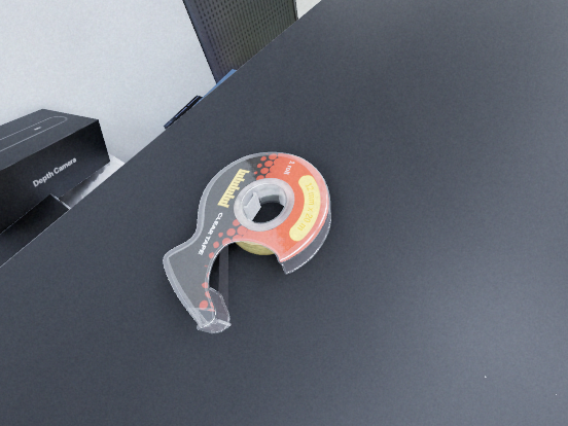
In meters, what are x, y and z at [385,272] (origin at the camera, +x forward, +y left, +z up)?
(0.137, -0.045, -0.026)

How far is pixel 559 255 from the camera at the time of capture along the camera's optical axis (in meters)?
0.127

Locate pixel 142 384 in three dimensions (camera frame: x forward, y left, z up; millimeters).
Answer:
(130, 59, -71)

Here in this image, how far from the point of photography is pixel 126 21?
52.5 centimetres

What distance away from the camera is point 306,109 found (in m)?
0.205

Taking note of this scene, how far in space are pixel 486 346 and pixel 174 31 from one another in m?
0.694

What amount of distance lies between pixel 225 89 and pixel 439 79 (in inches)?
6.00

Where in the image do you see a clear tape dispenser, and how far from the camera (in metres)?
(228, 218), 0.148 metres

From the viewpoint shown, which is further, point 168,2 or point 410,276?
point 168,2

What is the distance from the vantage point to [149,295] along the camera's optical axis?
0.496ft

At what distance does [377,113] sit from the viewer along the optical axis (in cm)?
19.1

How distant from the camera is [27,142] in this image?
0.409 meters

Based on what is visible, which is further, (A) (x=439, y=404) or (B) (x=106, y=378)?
(B) (x=106, y=378)

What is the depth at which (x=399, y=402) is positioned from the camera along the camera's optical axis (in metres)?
0.111

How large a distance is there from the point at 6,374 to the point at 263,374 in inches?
4.71

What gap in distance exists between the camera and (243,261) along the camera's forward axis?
15.2cm

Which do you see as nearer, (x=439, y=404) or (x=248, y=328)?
(x=439, y=404)

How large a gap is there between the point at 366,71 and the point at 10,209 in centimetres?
43.8
